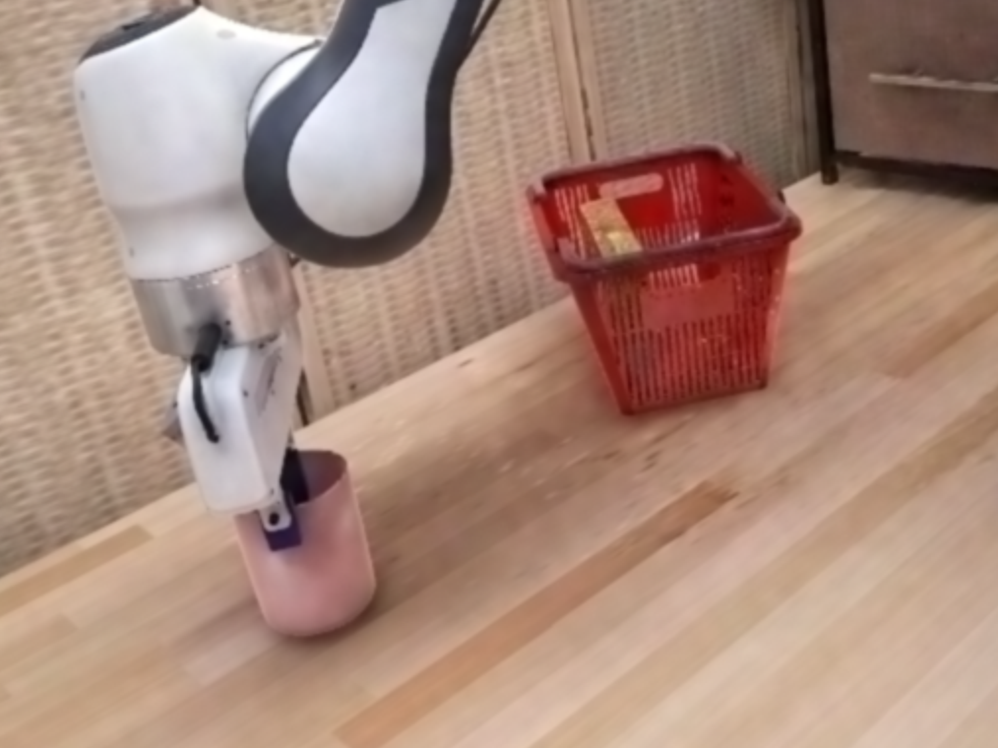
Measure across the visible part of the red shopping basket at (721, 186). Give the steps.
True size ≈ 17.1 cm
Edge pixels: (572, 296), (789, 253)
Size in pixels = √((789 - 572)² + (296 - 253)²) = 221 px
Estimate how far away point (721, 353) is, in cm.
109.3
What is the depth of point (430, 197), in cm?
60.7
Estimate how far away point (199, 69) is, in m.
0.64
